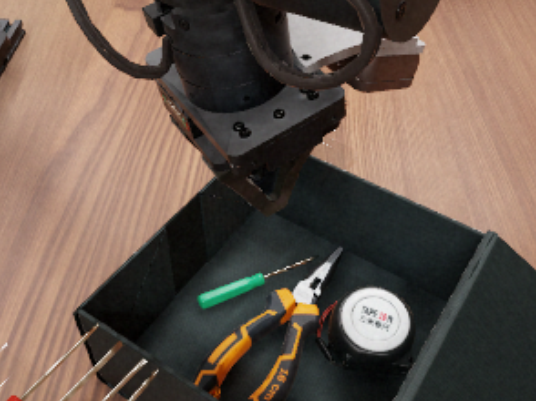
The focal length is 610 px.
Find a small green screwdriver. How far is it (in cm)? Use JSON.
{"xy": [205, 303], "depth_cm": 43.8}
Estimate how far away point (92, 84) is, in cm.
62.9
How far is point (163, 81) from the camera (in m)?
0.315
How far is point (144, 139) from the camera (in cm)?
57.3
